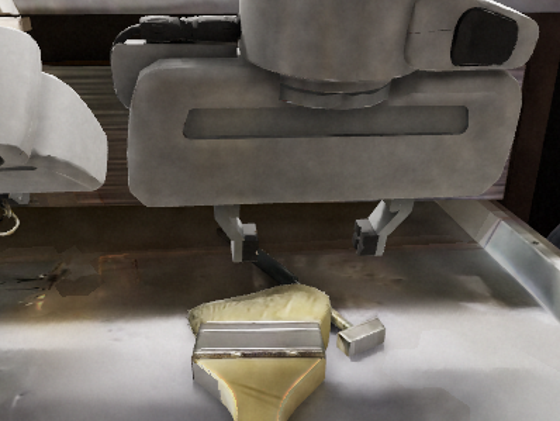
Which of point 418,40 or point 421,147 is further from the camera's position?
point 421,147

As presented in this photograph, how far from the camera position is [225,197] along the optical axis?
0.258 metres

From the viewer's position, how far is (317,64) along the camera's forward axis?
0.672 feet

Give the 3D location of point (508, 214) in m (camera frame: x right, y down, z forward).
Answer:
(0.203, 0.004, 0.455)

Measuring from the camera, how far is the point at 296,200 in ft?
0.876

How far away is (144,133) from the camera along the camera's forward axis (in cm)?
23.2

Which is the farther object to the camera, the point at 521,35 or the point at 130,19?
the point at 130,19

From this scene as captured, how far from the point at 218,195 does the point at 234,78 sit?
61mm

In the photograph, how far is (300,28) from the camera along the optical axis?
0.655ft

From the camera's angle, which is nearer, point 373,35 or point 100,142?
point 373,35

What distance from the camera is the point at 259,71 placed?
0.743ft

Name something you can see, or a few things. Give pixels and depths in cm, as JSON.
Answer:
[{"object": "wooden handled paint brush", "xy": [252, 354], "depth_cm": 29.2}]

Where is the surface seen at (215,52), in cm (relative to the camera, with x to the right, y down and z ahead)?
(-3.0, -7.3, 23.2)

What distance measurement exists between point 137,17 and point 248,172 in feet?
0.633

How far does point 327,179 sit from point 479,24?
9.7cm

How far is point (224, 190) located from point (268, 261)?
160 mm

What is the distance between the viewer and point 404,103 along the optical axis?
0.246m

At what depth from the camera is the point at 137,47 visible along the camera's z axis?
0.224 meters
